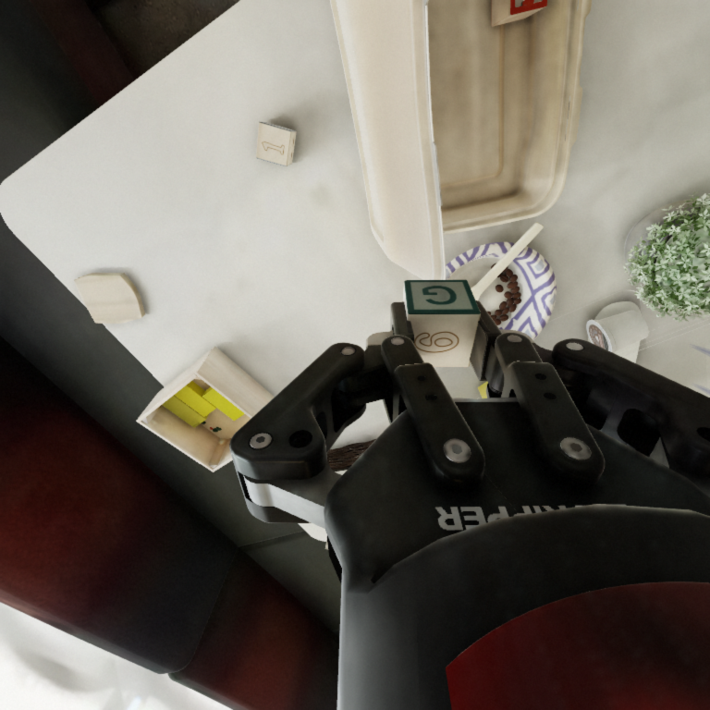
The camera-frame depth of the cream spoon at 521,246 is 36 centimetres.
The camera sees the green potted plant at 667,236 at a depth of 33 centimetres.
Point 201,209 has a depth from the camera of 38 centimetres.
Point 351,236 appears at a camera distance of 40 centimetres.
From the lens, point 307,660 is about 140 centimetres away.
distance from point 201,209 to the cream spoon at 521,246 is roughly 34 centimetres
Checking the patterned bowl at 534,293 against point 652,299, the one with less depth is point 652,299.
